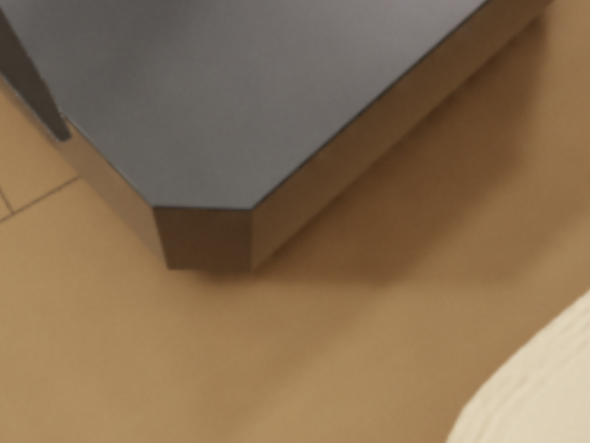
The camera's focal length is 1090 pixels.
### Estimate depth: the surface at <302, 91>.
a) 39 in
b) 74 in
a

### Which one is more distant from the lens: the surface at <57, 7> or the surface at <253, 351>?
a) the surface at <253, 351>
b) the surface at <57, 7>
a

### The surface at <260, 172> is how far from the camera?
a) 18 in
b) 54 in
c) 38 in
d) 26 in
c

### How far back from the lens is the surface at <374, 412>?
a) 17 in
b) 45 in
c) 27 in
b

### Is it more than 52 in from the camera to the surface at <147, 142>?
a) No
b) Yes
a

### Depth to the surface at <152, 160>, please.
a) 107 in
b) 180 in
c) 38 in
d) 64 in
c

